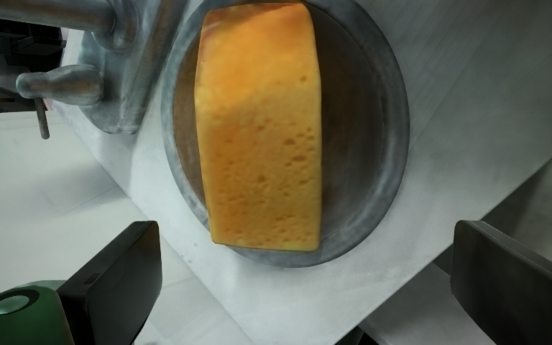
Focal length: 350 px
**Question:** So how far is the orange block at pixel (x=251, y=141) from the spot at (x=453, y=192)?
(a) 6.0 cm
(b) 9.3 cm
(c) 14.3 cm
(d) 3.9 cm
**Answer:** b

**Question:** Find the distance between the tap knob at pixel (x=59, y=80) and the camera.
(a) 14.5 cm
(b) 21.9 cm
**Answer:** b

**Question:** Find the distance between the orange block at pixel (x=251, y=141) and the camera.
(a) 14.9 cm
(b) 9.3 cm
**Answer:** a

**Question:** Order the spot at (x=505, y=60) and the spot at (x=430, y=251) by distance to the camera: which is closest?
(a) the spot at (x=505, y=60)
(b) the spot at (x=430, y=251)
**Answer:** a

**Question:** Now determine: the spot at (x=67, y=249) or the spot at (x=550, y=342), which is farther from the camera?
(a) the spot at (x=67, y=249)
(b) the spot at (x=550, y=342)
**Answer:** a

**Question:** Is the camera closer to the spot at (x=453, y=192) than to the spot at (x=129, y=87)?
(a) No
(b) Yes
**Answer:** b

